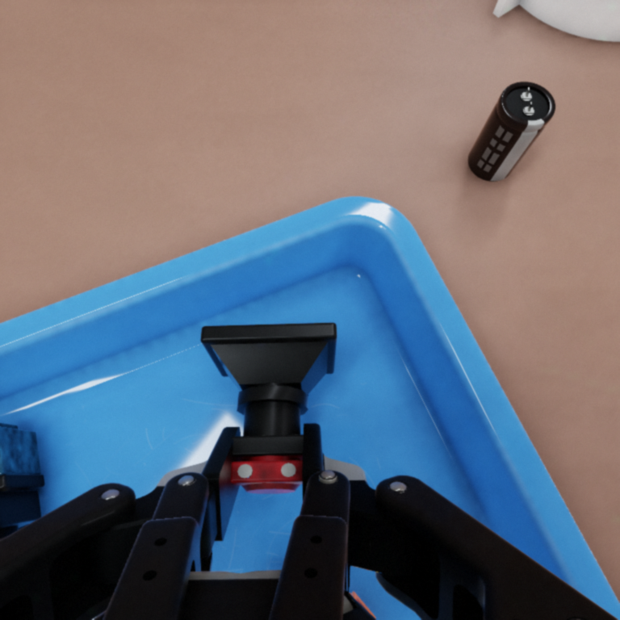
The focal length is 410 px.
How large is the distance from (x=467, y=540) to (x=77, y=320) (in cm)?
17.2

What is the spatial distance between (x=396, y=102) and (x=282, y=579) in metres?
0.267

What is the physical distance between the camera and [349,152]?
251mm

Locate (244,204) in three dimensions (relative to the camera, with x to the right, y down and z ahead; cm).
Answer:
(-3.8, -6.1, 24.2)

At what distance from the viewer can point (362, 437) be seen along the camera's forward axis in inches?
7.88

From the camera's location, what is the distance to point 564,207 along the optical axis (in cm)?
23.9

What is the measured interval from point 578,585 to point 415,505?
4.01 inches

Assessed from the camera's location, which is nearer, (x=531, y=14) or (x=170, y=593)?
(x=170, y=593)

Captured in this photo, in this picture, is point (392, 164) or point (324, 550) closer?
point (324, 550)

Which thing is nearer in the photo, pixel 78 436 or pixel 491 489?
pixel 491 489

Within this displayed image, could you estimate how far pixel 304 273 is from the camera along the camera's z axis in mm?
217

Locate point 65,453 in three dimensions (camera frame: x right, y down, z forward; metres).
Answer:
(-0.117, 0.069, 0.200)

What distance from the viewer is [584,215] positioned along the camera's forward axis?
0.778ft

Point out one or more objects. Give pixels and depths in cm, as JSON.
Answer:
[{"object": "black capacitor", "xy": [528, 102], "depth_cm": 20.6}]

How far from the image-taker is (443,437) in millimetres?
200

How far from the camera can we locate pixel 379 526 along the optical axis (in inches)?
4.15

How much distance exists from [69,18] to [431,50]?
248 millimetres

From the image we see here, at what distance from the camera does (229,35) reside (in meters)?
0.281
